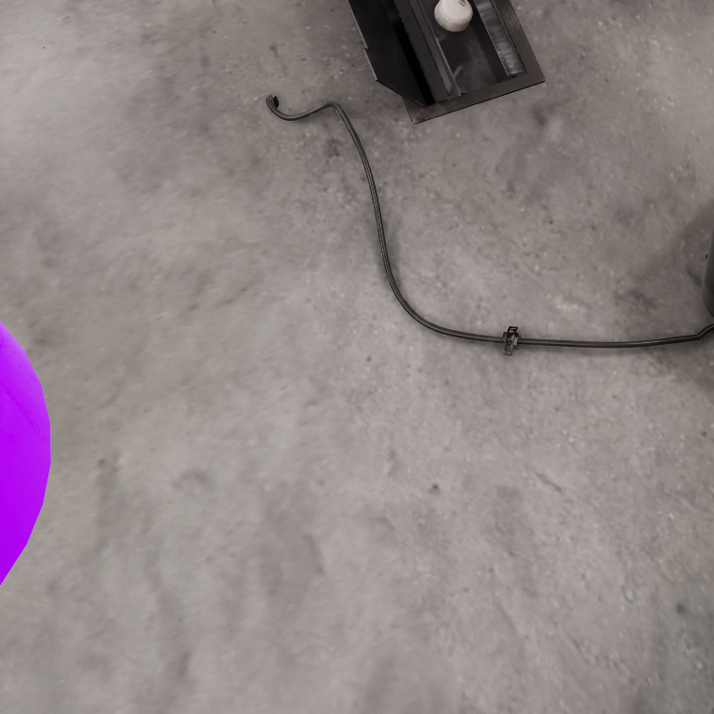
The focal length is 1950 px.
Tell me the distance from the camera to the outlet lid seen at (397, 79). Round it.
Approximately 1.9 m.
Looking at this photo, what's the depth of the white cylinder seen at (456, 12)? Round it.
That's 1.9 m.
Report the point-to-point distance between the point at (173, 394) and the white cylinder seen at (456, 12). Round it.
Approximately 0.5 m.
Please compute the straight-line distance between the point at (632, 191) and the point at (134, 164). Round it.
Roughly 0.5 m.
